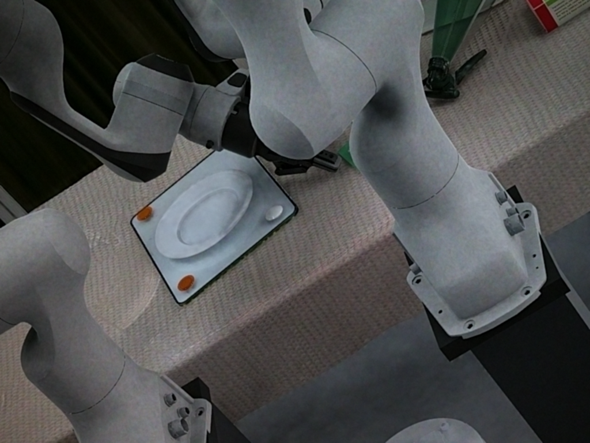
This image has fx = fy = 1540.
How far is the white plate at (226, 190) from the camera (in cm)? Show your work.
Physical size ≈ 18.1 cm
Edge pixels: (160, 252), (248, 174)
Apparent size = √((248 − 160)² + (252 − 174)²) = 118 px
Distance = focal length × physical size ÷ apparent size = 1540 × 18.1 ÷ 118 = 236.2 cm
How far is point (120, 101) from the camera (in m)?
2.191
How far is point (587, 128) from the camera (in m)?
2.073
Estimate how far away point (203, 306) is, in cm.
223.8
